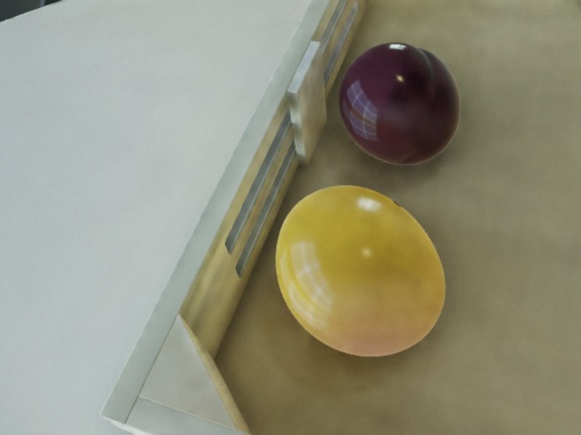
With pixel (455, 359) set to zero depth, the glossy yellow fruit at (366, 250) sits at -0.035 metres.
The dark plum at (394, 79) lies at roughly 0.221 metres from the camera.
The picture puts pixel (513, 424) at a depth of 0.196 metres.
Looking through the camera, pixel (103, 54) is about 0.330 metres away.
